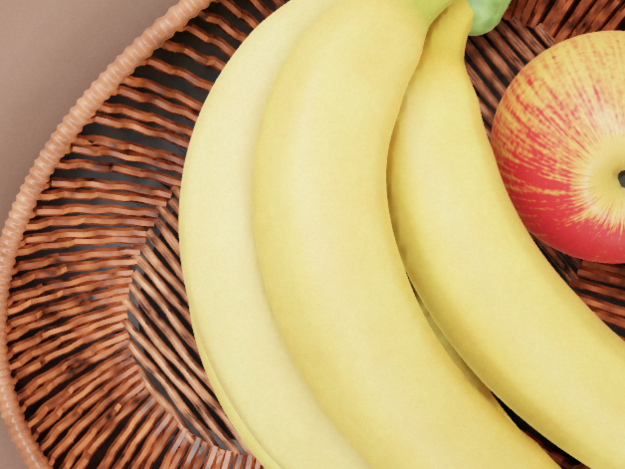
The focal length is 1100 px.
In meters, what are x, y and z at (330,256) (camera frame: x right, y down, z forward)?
(0.005, 0.006, 0.304)

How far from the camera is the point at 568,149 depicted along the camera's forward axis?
332mm

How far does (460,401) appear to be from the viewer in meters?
0.32

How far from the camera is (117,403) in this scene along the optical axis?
412mm

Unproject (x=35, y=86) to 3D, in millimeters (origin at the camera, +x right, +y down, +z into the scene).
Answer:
(-104, -55, 403)

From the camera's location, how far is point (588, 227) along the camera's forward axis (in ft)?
1.11

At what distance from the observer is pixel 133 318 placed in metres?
0.41

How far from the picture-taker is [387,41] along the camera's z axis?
0.32m

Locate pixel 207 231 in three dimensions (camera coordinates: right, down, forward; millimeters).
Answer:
(-31, -1, 327)

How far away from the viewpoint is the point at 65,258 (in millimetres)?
395

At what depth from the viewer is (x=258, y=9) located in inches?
14.76

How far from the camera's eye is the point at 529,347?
1.070ft
